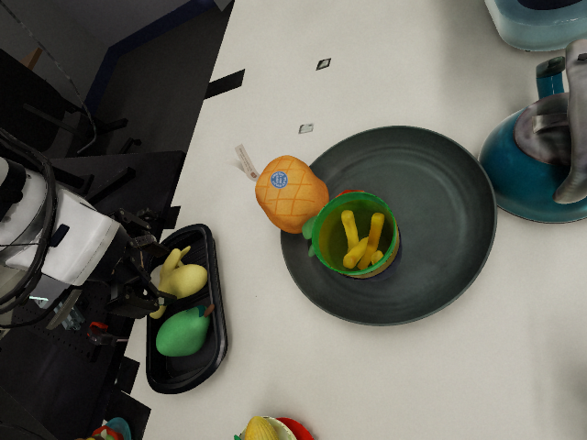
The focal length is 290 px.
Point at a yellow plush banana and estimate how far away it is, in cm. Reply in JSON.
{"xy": [174, 269], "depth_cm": 45.1}
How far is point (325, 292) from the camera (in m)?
0.367
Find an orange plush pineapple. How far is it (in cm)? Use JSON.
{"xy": [288, 203], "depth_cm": 33.8}
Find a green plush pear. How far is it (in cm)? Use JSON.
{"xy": [183, 342], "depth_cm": 40.5}
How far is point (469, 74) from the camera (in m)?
0.389
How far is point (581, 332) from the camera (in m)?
0.256
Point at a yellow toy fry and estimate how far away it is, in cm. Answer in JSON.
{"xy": [377, 231], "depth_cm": 29.0}
